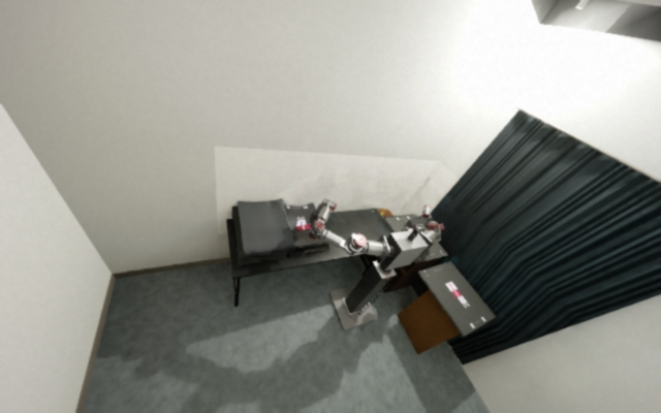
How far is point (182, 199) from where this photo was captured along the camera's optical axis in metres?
1.71

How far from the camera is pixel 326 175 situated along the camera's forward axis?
2070 mm

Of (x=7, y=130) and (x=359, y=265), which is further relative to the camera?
(x=359, y=265)

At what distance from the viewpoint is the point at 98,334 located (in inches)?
66.86

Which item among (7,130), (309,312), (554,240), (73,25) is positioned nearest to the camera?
(73,25)

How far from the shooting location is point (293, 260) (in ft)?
6.14

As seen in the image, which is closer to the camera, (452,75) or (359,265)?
(452,75)

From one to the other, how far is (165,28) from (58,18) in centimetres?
36.5

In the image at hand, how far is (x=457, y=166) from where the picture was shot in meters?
2.36

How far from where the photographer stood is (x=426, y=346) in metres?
2.27

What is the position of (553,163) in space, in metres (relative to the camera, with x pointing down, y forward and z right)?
(-0.323, 1.692, 1.677)

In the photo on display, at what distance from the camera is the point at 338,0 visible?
1181 millimetres

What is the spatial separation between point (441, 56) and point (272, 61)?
3.997ft

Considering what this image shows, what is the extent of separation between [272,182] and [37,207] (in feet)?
4.23

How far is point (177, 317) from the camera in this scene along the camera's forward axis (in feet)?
6.46

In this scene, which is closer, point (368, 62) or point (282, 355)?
point (368, 62)

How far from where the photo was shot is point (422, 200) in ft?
9.08

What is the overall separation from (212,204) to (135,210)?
0.49 meters

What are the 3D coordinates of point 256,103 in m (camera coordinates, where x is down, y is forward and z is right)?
(-0.642, 1.404, -0.462)

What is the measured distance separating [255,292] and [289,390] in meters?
0.90

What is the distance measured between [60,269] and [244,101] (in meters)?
1.49

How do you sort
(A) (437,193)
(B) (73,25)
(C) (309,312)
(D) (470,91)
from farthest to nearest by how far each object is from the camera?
(A) (437,193) → (C) (309,312) → (D) (470,91) → (B) (73,25)

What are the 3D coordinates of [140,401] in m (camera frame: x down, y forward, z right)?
(1.356, 1.564, -1.320)
